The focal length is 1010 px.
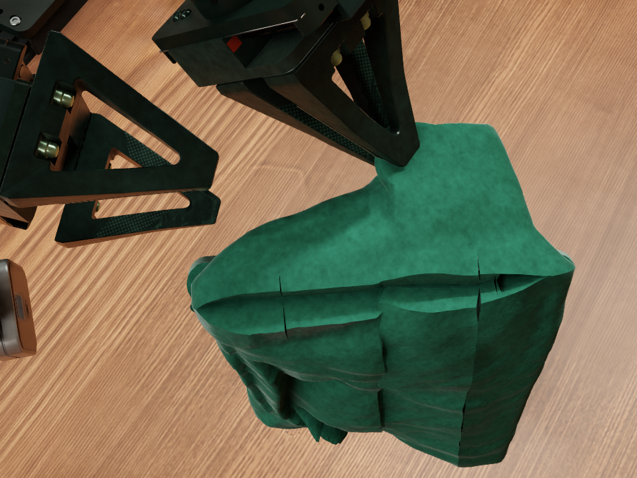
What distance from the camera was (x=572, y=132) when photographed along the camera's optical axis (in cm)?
79.8

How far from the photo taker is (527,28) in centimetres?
85.3

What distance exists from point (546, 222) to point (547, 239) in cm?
1.4

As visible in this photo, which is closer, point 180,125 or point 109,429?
point 180,125

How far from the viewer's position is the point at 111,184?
1.311 feet

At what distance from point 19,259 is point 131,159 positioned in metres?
0.314

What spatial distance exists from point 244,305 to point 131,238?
35.3 cm

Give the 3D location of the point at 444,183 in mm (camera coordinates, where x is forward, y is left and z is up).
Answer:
(434, -54, 24)

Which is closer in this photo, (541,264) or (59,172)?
(59,172)

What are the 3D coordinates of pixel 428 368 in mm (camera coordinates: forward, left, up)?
(466, -51, -60)

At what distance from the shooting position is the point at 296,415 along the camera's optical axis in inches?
22.65

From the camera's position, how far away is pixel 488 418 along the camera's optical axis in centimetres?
53.3

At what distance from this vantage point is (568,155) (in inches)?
31.04

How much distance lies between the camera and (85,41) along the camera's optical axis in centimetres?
88.8

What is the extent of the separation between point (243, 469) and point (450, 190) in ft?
1.088

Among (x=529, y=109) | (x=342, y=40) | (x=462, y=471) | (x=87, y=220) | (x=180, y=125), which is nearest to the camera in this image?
(x=342, y=40)

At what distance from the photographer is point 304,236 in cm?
44.1
